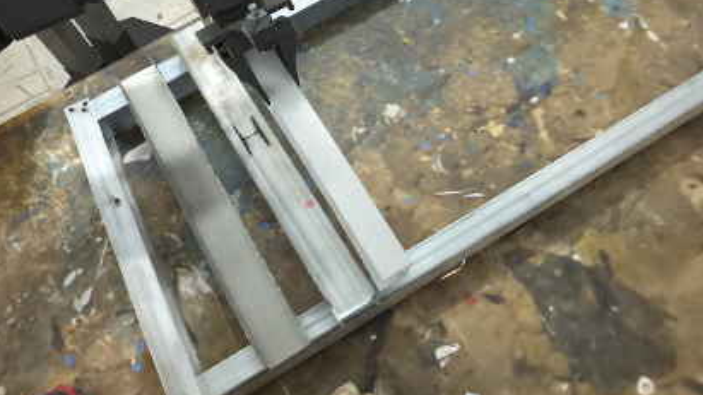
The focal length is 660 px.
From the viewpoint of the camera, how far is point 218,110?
2.728ft

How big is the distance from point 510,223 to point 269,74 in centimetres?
33.3

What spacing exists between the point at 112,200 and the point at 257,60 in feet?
0.890

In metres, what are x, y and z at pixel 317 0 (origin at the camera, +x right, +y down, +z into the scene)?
(-0.049, -0.282, 0.928)

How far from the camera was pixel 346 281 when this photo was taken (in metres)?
0.733

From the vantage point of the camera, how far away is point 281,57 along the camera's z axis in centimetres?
73.7

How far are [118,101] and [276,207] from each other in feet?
0.972

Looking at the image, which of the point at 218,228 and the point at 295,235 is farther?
the point at 218,228

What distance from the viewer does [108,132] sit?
938mm

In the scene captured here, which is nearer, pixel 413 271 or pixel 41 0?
pixel 41 0

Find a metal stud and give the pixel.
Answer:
(286, 190)

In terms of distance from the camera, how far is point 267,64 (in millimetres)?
735

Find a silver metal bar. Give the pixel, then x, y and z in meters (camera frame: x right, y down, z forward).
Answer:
(146, 300), at (-0.240, 0.119, 0.787)

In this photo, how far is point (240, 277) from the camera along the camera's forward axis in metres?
0.784

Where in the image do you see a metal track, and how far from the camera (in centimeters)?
(202, 182), 83.6 centimeters

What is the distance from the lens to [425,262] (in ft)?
2.526

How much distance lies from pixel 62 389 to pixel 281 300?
0.872 feet

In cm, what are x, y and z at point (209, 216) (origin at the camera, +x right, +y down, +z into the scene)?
(-17.4, 2.2, 81.8)

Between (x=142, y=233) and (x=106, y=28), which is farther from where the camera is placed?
(x=106, y=28)

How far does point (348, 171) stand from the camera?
0.693 metres
